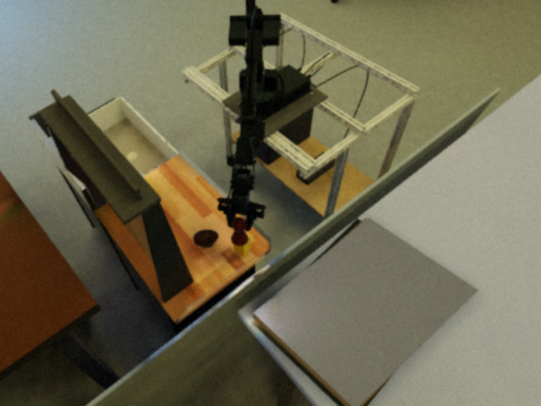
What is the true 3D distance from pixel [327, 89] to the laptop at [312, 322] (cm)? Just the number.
158.2
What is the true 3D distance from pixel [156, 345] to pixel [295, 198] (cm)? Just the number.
77.9
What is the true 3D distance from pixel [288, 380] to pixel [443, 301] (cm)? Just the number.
40.1
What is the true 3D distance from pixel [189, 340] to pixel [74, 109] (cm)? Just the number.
51.0
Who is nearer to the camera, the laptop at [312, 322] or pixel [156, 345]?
laptop at [312, 322]
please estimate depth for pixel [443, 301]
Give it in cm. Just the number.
82.3
